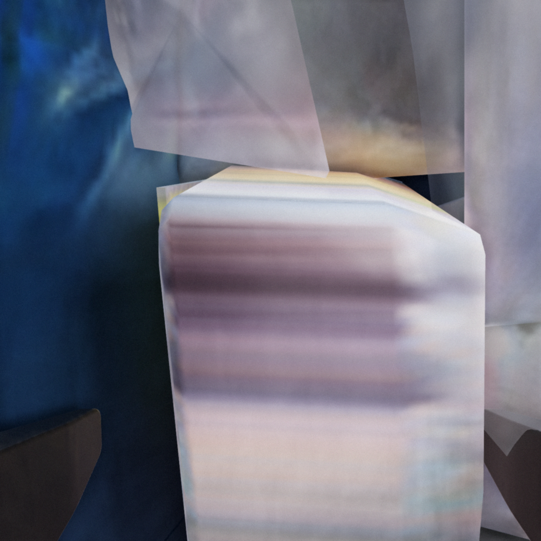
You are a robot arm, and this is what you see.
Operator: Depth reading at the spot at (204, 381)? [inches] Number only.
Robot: 3.0
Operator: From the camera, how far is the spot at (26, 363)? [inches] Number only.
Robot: 3.9
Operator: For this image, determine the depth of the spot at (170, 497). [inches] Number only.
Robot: 5.4
